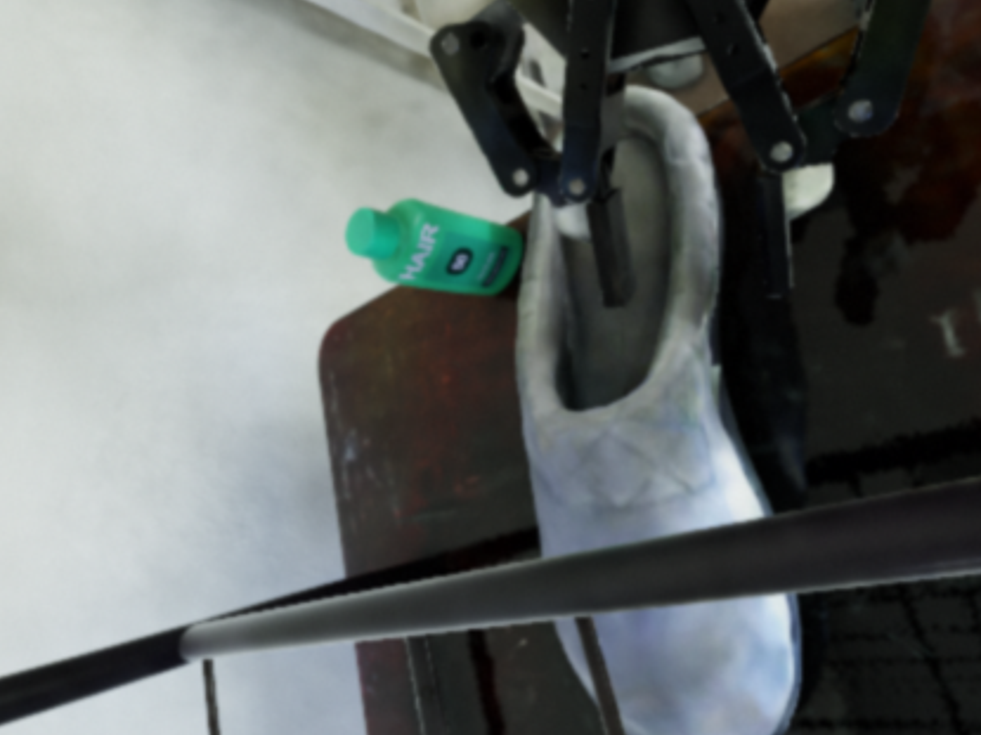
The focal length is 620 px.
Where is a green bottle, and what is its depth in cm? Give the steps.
Position in the image: (438, 265)
Opposite edges: (437, 290), (459, 212)
Size in the image = √((459 − 437)² + (290 − 212)²) = 81 px
Real size ≈ 3.9 cm
Distance from the camera = focal length × real size ÷ size in the image = 620 × 3.9 ÷ 81 = 29.9 cm
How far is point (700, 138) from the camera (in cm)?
23.6
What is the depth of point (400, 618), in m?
0.17
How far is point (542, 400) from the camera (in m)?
0.22
